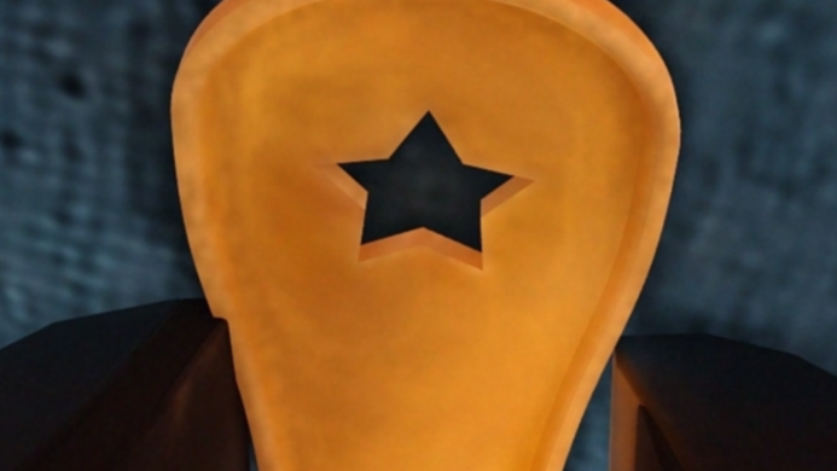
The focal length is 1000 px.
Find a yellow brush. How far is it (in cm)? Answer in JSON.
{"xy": [420, 388], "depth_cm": 6.8}
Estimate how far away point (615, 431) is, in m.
0.063
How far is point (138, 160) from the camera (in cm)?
6.5
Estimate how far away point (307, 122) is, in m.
0.054
